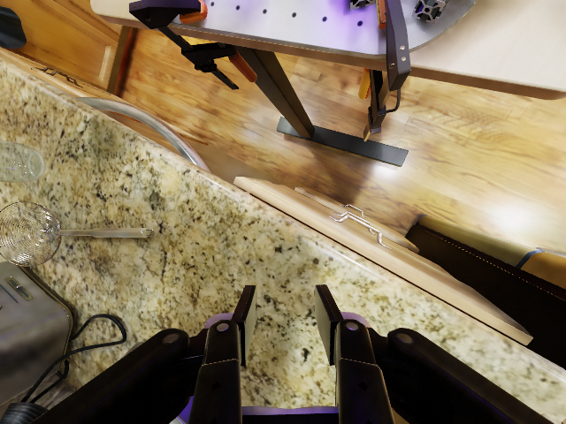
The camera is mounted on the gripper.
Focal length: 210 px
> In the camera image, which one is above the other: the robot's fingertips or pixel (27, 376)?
the robot's fingertips
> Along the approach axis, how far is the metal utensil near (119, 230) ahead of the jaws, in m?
0.250
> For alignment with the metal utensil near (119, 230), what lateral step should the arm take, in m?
left 0.301
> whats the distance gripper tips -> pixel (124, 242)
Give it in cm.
41.5
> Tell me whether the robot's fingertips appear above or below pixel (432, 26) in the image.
below
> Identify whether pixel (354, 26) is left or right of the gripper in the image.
right
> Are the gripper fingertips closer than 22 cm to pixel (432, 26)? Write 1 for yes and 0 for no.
0
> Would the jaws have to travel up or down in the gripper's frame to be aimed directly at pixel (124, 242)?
down
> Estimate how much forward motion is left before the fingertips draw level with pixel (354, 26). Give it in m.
0.124
